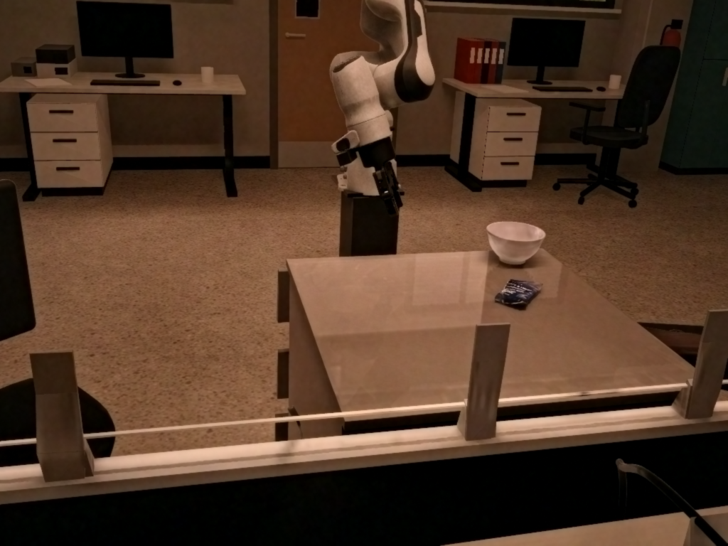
- depth reading for the surface at (50, 513): 89 centimetres.
- the surface at (723, 387) ↔ the surface at (343, 92) distance: 108 centimetres.
- straight-line distance the surface at (50, 513) to the surface at (423, 44): 113 centimetres.
- lens-to-surface at (35, 531) distance: 89 centimetres.
